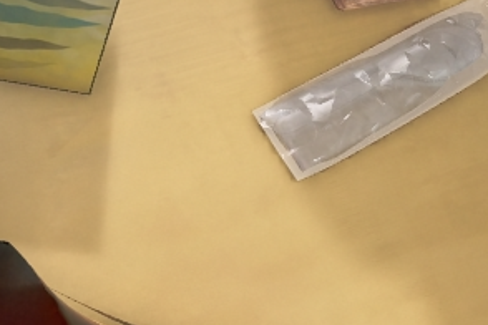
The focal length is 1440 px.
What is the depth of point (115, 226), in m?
0.778
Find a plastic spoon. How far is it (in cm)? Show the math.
Position in the image: (337, 120)
Edges: (382, 41), (424, 112)
Apparent size = √((424 - 382)² + (112 - 41)²) = 82 px
Real size ≈ 5.0 cm
Depth = focal length × real size / apparent size = 1440 × 5.0 / 82 = 87.8 cm
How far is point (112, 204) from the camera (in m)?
0.783
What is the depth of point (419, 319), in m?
0.804
